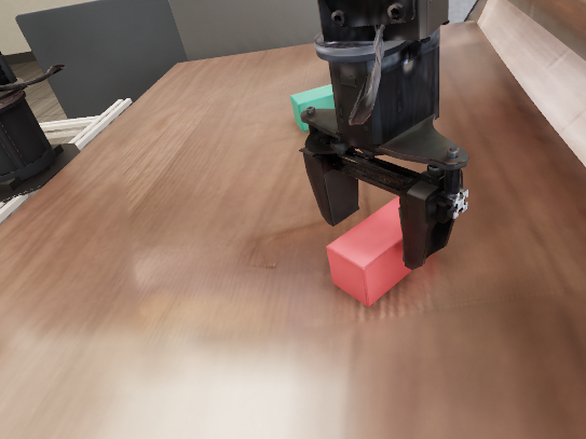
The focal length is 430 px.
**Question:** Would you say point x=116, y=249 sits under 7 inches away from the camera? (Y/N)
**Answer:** N

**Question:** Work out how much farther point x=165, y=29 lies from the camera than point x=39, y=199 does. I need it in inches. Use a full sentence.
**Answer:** Depth-wise, point x=165, y=29 exceeds point x=39, y=199 by 19.0 inches.

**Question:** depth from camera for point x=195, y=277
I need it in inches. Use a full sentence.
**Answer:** The camera's distance to point x=195, y=277 comes out to 11.0 inches.

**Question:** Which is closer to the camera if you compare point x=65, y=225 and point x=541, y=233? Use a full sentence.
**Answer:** Between point x=65, y=225 and point x=541, y=233, the one closer to the camera is point x=541, y=233.

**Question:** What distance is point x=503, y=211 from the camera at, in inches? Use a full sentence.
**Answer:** From the viewpoint of this photo, point x=503, y=211 is 10.8 inches away.

